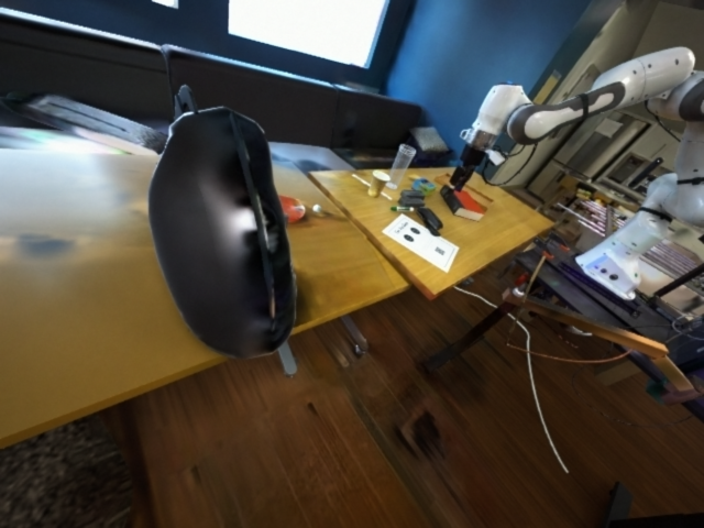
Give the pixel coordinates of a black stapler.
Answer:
(431, 222)

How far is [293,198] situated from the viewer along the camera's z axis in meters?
0.931

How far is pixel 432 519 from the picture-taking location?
3.397ft

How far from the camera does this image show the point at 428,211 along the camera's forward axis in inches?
45.06

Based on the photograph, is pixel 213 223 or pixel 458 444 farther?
pixel 458 444

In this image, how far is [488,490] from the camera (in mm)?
1178

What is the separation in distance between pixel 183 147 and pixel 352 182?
91.1 cm

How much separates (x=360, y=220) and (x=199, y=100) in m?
1.363

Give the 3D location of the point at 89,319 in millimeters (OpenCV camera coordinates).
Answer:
(-460, 97, 463)

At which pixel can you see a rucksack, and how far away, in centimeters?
[206, 189], 40.9 centimeters

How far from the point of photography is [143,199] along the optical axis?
71.1cm

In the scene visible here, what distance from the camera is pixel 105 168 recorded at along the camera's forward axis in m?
0.749

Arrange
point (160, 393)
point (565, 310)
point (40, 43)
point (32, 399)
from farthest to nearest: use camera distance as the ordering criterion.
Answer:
point (40, 43), point (160, 393), point (565, 310), point (32, 399)

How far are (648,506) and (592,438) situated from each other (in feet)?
1.052

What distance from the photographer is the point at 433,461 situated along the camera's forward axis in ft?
3.897

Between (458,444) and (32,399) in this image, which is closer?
(32,399)

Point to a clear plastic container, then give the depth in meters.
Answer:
(394, 178), 1.287 meters

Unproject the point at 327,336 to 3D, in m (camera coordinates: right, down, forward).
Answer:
(-0.138, 0.401, 1.467)

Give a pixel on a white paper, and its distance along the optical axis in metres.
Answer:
(418, 244), 1.019 metres

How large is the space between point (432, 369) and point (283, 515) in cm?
91.7

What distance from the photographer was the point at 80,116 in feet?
3.894
